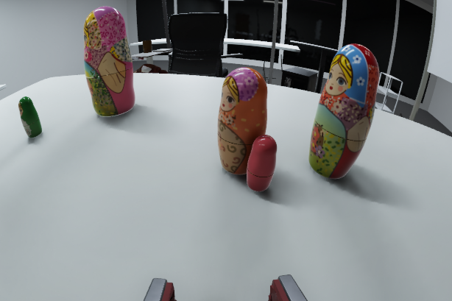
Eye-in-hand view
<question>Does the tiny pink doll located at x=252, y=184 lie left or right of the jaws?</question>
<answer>right</answer>
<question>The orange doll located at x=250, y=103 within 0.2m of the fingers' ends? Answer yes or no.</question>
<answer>yes</answer>
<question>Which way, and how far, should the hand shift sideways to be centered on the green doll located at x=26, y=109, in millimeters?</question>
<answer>left 280mm</answer>
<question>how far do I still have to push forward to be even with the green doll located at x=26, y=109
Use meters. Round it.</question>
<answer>0.17m</answer>
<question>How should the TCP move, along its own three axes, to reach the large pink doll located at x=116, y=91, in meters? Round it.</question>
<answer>left 0.14m; up 0.13m; forward 0.22m</answer>
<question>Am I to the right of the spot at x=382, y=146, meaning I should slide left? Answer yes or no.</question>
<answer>no</answer>
